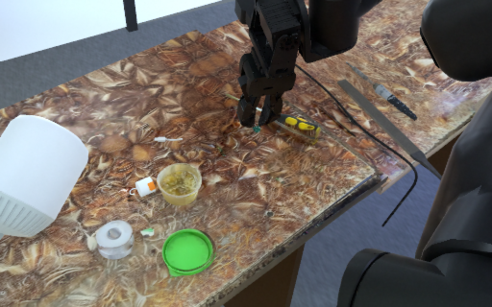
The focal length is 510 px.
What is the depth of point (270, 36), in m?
0.716
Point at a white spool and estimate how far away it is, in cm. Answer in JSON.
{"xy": [122, 240], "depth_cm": 74.5}
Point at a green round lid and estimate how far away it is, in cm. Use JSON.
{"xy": [188, 243], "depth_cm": 77.8}
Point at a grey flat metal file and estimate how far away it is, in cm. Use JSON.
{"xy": [383, 123], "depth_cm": 102.2}
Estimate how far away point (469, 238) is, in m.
0.331
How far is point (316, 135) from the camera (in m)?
0.940
